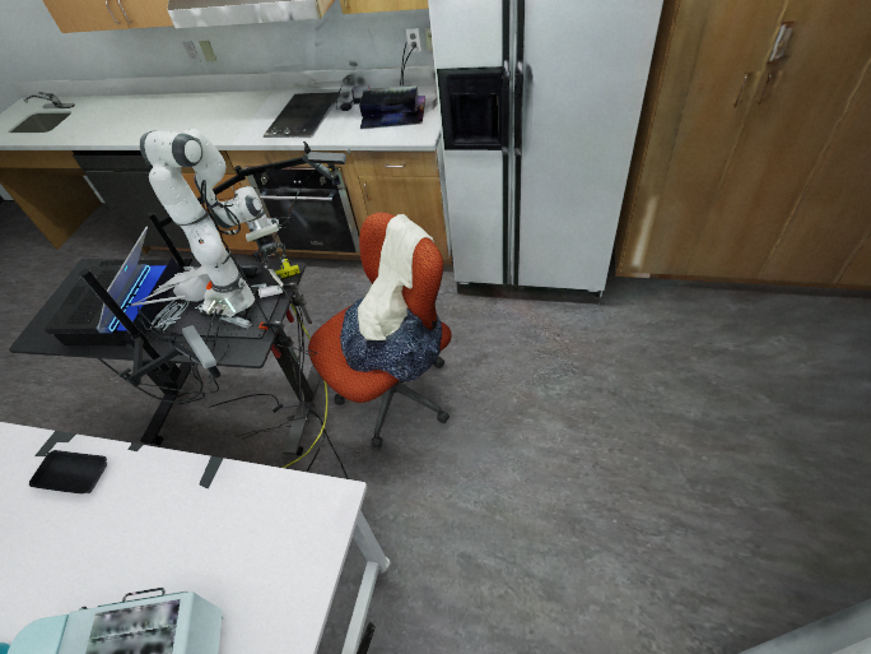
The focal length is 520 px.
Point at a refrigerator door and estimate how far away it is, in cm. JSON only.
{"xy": [564, 41], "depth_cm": 197.6}
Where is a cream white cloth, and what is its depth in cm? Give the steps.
Pixel: (375, 323)
Edge pixels: (372, 340), (414, 223)
Span in the image = √((414 − 372)² + (340 − 223)²) = 124 px
Actual span ≈ 50.1 cm
Distance from the camera = focal length × actual span / span in the image = 520 × 50.1 / 124 = 210.1 cm
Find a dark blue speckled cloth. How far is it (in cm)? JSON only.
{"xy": [399, 349], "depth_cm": 216.5}
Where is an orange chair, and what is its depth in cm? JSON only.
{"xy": [340, 379], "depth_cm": 229.0}
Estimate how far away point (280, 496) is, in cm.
164.2
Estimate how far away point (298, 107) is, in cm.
303.2
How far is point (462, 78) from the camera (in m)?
2.165
